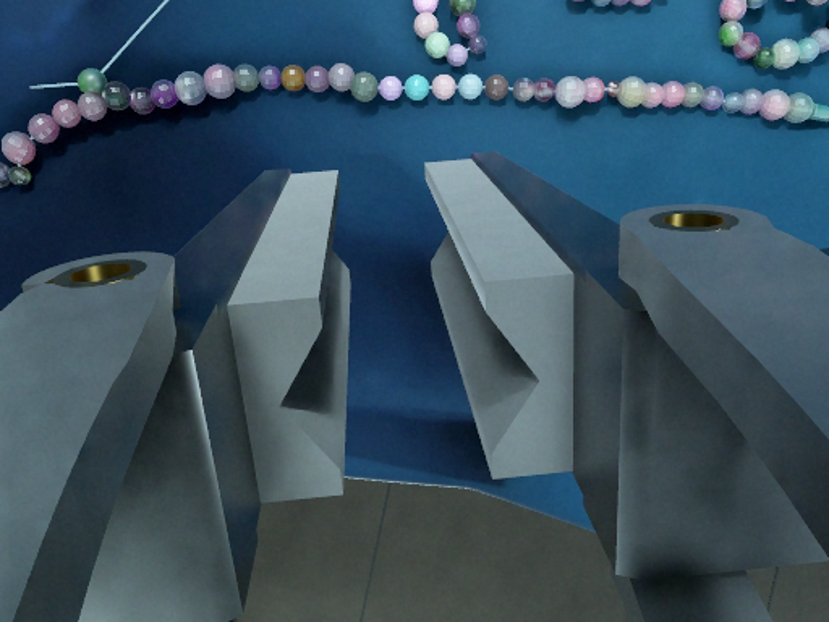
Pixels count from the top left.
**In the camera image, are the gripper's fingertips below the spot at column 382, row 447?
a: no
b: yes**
a

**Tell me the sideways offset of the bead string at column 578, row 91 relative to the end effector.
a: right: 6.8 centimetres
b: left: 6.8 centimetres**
a

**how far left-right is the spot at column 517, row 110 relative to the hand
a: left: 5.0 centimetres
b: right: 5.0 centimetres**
b

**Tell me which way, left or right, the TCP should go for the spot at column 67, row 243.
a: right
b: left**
b

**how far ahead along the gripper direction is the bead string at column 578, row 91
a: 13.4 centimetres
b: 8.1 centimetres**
a

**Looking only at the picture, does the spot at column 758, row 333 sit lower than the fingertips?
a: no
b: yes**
b

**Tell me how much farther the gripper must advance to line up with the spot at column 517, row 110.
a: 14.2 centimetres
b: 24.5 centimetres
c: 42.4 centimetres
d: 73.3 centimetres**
a

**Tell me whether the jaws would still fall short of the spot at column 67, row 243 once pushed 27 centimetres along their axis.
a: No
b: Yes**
a

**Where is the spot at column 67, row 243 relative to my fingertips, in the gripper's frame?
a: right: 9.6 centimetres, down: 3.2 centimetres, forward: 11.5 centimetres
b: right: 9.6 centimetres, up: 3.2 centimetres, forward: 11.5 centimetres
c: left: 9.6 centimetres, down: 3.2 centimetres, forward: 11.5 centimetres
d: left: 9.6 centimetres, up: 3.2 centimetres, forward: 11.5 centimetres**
c

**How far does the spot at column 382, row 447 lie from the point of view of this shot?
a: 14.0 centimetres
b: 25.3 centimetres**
b

